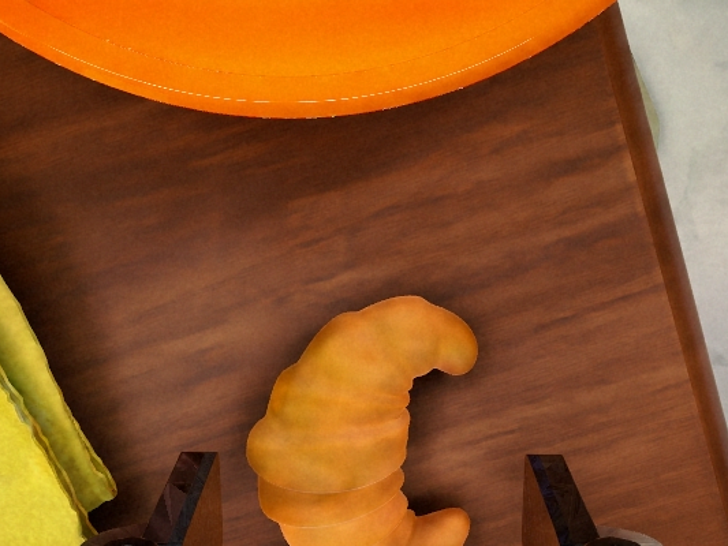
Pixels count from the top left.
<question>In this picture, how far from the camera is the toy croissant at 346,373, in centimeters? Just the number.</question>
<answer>17.9</answer>
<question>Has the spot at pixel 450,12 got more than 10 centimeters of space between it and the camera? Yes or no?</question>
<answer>Yes</answer>
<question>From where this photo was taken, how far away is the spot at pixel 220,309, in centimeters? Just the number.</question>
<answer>19.5</answer>
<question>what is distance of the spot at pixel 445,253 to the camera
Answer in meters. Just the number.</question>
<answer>0.193</answer>
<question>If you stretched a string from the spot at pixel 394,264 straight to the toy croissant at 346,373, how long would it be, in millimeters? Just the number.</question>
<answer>28</answer>
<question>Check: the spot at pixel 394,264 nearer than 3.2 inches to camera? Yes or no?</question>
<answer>No</answer>
